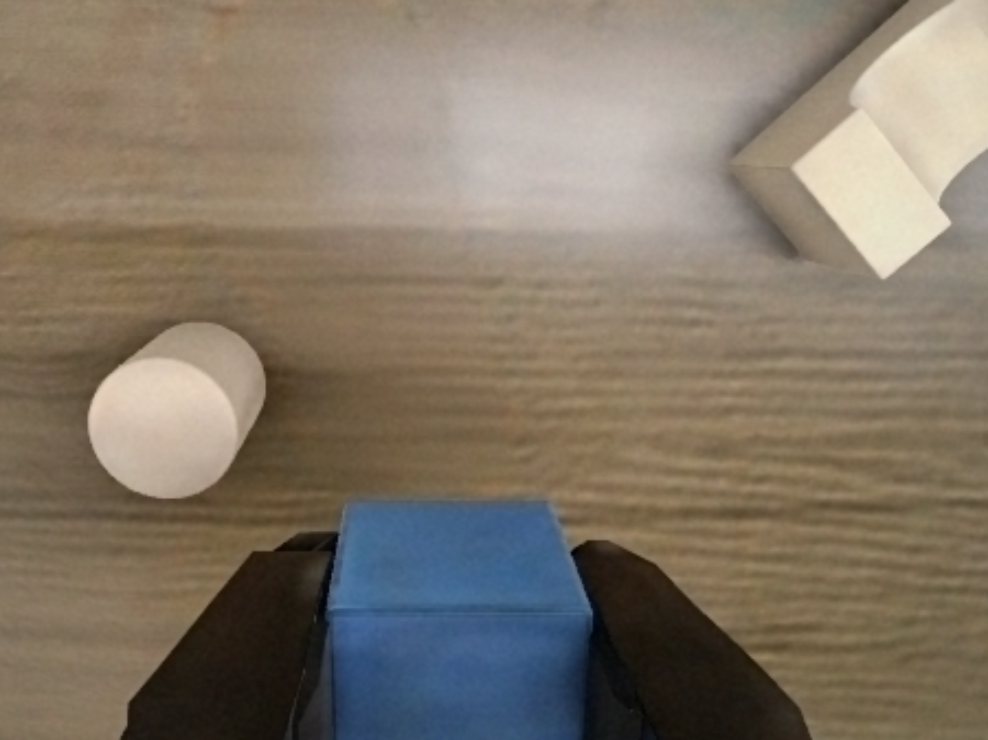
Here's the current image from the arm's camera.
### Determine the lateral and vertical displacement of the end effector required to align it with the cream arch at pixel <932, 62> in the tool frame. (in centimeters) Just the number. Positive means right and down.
(9.2, -7.9)

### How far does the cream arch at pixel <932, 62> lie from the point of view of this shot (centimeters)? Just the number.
15.1

